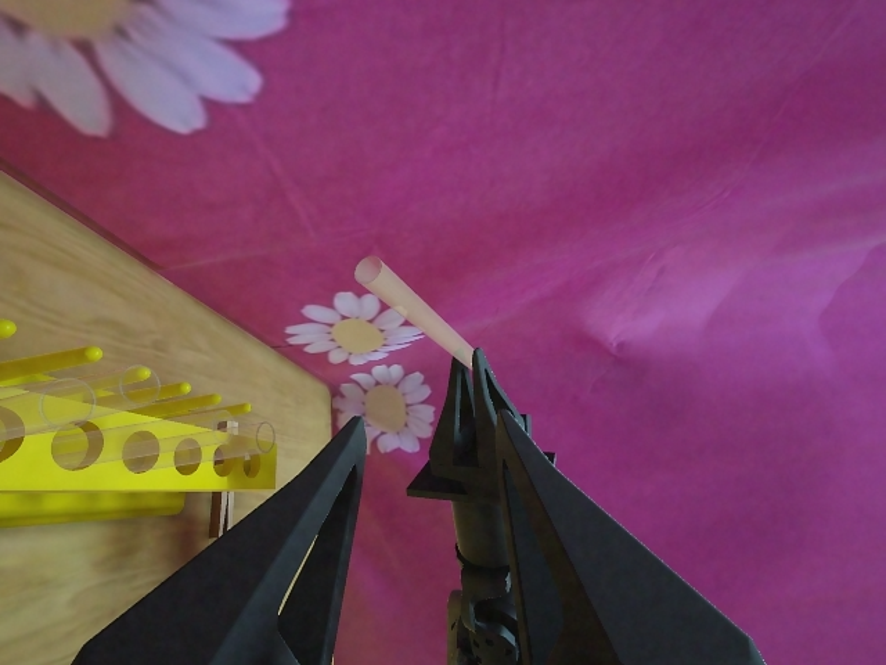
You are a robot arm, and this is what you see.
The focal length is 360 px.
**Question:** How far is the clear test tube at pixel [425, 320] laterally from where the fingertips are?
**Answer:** 0.5 cm to the left

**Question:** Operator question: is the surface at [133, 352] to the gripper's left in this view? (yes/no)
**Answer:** Yes

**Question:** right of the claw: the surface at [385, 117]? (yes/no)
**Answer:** No

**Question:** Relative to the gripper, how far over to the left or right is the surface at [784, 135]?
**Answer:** 28.4 cm to the right

